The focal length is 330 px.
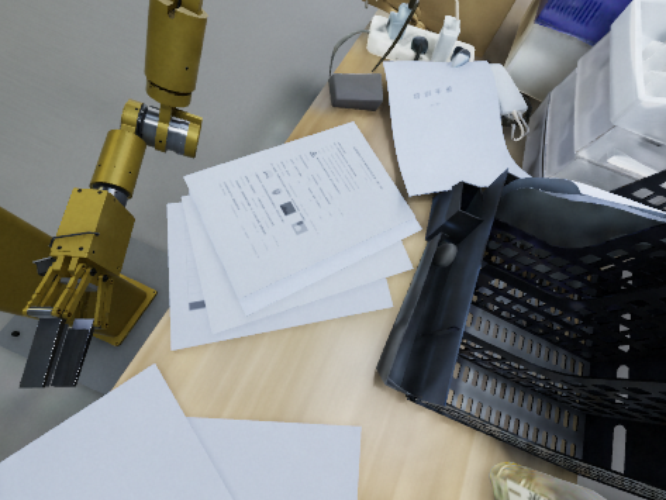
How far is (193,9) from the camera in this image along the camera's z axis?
0.44 meters

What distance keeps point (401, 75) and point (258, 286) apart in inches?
17.79

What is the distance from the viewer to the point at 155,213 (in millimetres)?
1280

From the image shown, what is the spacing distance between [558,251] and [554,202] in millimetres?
65

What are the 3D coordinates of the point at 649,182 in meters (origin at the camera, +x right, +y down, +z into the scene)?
(0.369, -0.079, 0.347)

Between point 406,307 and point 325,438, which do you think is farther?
point 406,307

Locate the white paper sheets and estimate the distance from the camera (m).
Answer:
[266,200], 0.514 m

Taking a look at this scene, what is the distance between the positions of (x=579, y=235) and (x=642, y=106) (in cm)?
17.4

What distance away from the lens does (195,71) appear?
19.28 inches

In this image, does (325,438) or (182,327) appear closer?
(325,438)

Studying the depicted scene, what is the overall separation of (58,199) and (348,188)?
123.6cm

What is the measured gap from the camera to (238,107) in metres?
1.49

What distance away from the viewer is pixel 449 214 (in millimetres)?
457

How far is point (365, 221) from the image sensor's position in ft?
1.70

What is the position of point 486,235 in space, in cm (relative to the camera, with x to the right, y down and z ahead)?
(19.4, -1.8, 39.2)

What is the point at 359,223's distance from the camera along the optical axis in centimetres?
51.5

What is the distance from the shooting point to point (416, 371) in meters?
0.43

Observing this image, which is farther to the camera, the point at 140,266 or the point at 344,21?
the point at 344,21
